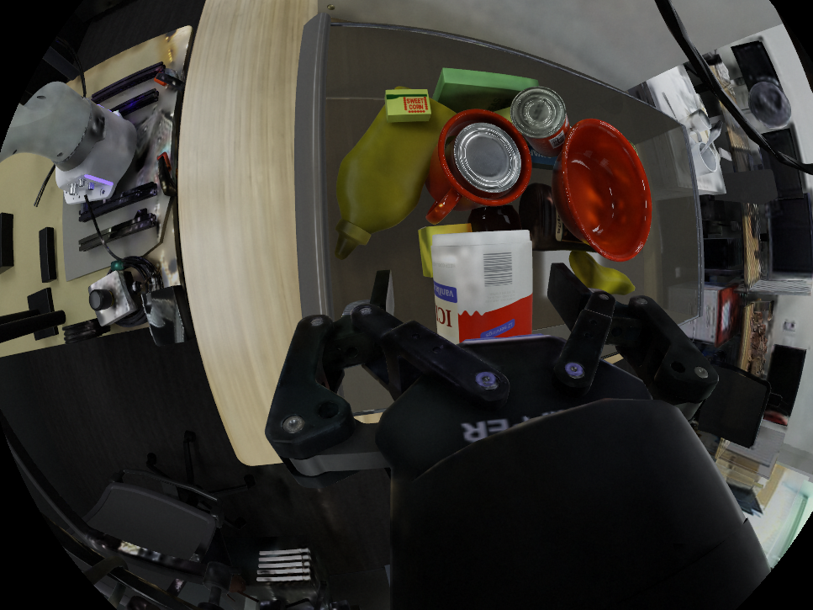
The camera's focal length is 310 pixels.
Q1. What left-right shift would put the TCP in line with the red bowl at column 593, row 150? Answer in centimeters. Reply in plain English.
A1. Looks like 18.4 centimeters to the right.

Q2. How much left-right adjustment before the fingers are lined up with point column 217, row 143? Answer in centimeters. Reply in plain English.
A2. Just about 24.2 centimeters to the left.

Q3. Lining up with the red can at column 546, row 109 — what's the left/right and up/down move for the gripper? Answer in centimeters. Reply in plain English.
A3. Roughly 9.0 centimeters to the right and 10.7 centimeters up.

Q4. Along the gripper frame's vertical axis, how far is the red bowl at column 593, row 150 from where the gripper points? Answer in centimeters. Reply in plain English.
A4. For the arm to point straight at the red bowl at column 593, row 150, its up/down shift in the tool frame is 7.5 centimeters up.

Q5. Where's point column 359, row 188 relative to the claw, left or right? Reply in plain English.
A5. Hmm, left.

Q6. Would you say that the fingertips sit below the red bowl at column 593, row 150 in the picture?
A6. Yes.

